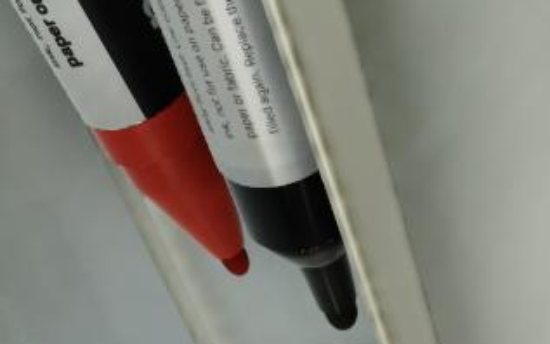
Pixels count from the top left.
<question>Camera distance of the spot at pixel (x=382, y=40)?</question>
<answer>I'd estimate 23.8 cm.</answer>
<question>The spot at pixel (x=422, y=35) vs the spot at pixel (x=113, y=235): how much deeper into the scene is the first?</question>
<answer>Looks like 6.7 cm.</answer>
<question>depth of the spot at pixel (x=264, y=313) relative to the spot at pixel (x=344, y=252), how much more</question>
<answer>Looks like 4.8 cm.</answer>
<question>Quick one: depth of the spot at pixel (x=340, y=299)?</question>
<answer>Its depth is about 14.3 cm.</answer>
